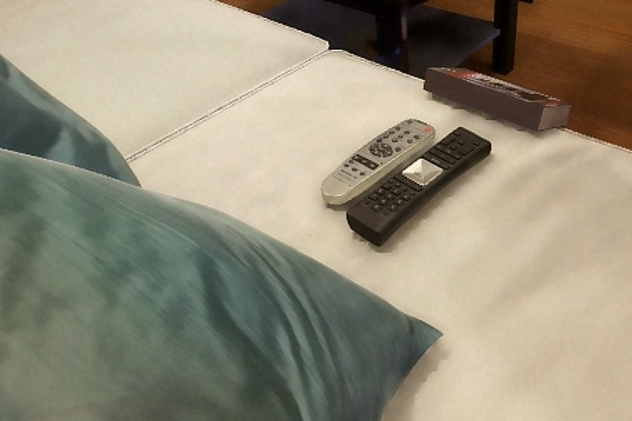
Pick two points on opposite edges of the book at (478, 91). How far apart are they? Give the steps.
Actual size ≈ 19.5 cm
Endpoints: (425, 74), (567, 121)
Apparent size = √((567 - 425)² + (121 - 74)²) = 150 px
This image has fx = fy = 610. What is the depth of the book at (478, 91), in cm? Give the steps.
Distance = focal length · actual size / apparent size = 610 · 19.5 / 150 = 79.3 cm
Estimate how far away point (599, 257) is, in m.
0.573
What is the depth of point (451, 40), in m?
1.746
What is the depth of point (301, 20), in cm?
193.2
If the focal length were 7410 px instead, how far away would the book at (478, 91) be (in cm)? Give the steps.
Distance = focal length · actual size / apparent size = 7410 · 19.5 / 150 = 963.3 cm
